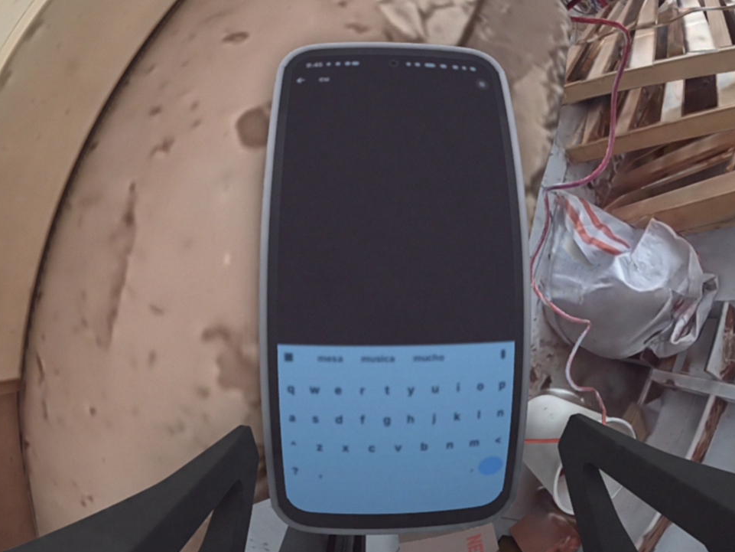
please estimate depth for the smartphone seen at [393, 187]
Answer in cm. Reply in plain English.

Its depth is about 10.1 cm.

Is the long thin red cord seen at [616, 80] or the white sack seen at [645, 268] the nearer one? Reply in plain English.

The long thin red cord is closest.

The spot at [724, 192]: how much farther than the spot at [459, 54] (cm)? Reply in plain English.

Roughly 38.3 cm farther from the camera.

